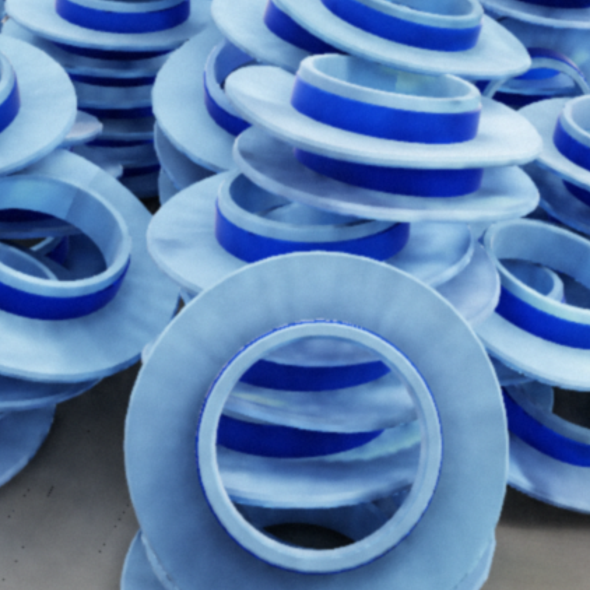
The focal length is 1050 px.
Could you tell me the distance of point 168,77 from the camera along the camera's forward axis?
0.546 m

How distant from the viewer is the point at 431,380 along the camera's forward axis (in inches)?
14.86

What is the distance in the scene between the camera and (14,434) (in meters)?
0.478

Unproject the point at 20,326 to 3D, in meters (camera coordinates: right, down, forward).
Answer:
(-0.113, 0.012, 0.447)

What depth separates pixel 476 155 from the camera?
394mm

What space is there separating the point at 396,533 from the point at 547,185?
27.6 cm

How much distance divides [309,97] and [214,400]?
0.434 ft

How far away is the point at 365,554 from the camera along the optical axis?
1.162 ft

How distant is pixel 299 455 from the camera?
40.4 cm

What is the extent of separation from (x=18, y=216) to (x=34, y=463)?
137 mm

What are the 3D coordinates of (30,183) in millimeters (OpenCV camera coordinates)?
(-122, -52, 491)

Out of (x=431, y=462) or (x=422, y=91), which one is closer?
(x=431, y=462)

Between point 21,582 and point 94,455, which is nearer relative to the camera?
point 21,582

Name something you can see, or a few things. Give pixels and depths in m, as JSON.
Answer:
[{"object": "heaped blue ring", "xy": [360, 113], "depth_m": 0.405}]

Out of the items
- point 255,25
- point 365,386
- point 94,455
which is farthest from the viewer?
point 255,25

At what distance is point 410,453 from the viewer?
0.408 meters

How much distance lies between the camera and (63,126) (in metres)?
0.500

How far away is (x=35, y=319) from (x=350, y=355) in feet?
0.469
